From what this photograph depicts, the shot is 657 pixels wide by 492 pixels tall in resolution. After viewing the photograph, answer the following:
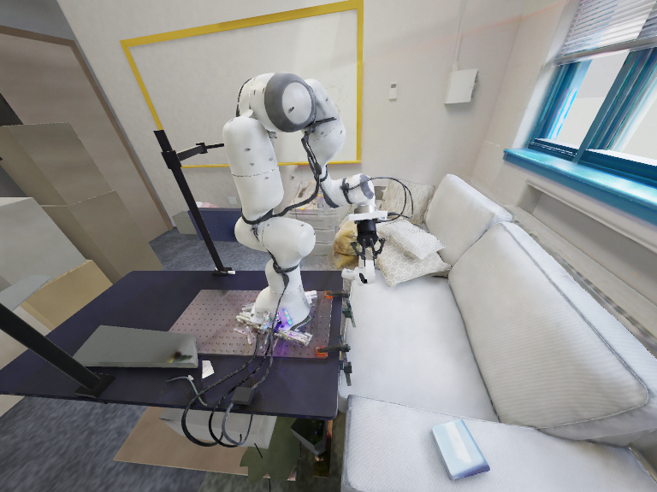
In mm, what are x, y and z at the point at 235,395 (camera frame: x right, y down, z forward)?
(-262, 421, 601)

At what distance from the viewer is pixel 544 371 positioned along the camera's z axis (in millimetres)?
716

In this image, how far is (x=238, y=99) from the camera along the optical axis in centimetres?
49.1

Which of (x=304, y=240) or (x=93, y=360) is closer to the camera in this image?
(x=304, y=240)

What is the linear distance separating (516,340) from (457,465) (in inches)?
19.62

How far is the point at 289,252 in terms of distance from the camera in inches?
22.62

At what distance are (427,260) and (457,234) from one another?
31.2cm

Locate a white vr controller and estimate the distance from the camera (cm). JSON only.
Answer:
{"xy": [370, 280], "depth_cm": 75.9}

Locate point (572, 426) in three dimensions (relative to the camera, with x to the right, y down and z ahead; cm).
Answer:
(72.7, 53.8, 63.4)

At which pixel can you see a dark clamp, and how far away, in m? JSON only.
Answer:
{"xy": [338, 347], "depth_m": 0.687}

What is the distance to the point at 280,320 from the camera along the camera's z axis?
0.757m

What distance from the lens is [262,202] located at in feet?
1.687

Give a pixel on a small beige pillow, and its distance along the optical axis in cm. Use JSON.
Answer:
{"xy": [425, 246], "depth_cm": 132.5}

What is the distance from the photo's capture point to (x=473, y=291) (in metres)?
1.139

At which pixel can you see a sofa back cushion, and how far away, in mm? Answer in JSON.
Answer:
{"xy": [542, 325], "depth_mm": 776}

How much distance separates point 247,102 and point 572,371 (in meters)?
1.177

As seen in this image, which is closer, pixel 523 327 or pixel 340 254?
pixel 523 327

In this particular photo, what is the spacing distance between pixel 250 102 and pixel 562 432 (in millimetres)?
1267

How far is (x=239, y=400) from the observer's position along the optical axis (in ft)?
1.934

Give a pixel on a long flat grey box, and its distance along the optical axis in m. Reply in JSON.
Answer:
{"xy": [135, 349], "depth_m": 0.730}

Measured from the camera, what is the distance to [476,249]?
1253 millimetres

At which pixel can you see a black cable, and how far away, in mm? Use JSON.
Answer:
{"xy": [237, 371], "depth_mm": 650}

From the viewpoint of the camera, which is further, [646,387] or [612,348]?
[612,348]
